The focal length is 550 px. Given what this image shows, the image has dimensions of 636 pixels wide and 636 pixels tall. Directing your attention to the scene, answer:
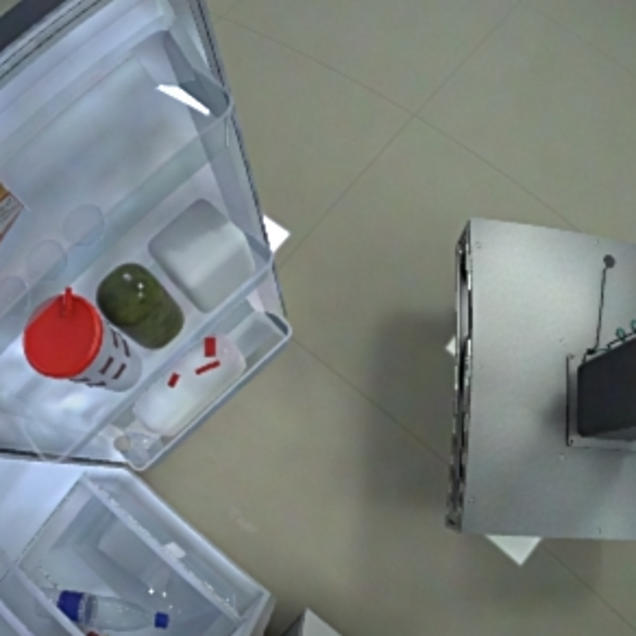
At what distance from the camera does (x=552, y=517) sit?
0.912 metres

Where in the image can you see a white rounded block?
(216,242)

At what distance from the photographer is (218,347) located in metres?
1.045

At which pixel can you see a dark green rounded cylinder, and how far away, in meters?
[129, 312], 0.611 meters

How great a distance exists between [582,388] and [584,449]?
116mm

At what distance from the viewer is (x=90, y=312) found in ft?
1.887

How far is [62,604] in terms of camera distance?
901mm

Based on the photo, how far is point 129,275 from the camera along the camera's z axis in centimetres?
61.6

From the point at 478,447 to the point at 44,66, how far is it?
87.9 cm

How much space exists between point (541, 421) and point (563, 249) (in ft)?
1.164

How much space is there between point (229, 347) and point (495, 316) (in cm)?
51.3

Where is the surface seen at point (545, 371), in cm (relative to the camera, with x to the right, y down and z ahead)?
(43.5, 8.9, 99.0)

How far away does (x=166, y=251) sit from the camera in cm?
67.5

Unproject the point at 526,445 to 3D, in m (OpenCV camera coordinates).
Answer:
(0.388, 0.221, 0.951)

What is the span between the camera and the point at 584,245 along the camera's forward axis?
1065 millimetres

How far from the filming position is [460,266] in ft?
3.795
